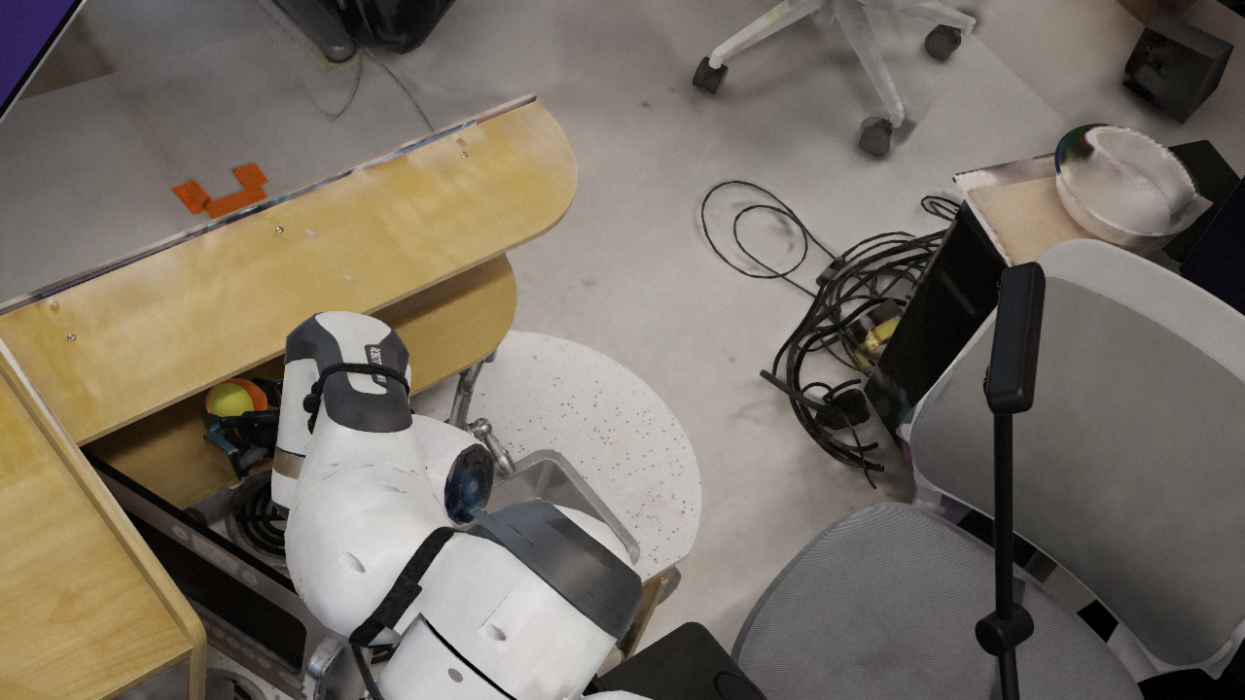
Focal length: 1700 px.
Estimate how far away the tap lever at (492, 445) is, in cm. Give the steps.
Physical span ≈ 7.5 cm
Edges: (477, 420), (510, 475)
Span in pixels = √((510 - 477)² + (475 - 420)²) = 64 px
Distance = focal length · physical span / span in pixels = 1700 · 7.5 / 64 = 199.2 cm
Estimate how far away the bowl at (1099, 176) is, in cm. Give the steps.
Physical span ≈ 22.4 cm
Edges: (1055, 152), (1194, 221)
Span in pixels = √((1194 - 1055)² + (221 - 152)²) = 155 px
Distance = focal length · physical span / span in pixels = 1700 · 22.4 / 155 = 245.7 cm
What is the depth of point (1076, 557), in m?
2.153
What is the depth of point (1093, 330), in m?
2.000
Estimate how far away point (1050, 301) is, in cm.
200.3
